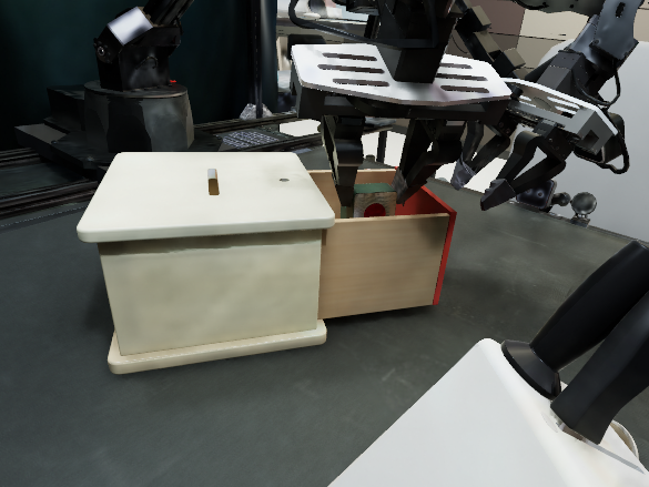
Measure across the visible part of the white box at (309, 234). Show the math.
Real size ~ 24.5 cm
Edges: (102, 266), (456, 213)
Apparent size = sqrt((456 - 102)**2 + (266 - 213)**2) = 358 px
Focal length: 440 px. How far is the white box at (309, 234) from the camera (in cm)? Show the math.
Distance from the camera = focal length * real size / apparent size = 440 * 24.5 / 358 = 30.1 cm
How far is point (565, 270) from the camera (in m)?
0.484
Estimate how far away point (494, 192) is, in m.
0.405
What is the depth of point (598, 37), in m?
0.380
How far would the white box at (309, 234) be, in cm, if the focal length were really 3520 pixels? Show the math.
Distance from the camera = focal length * real size / apparent size = 3520 * 24.5 / 358 = 240.9 cm
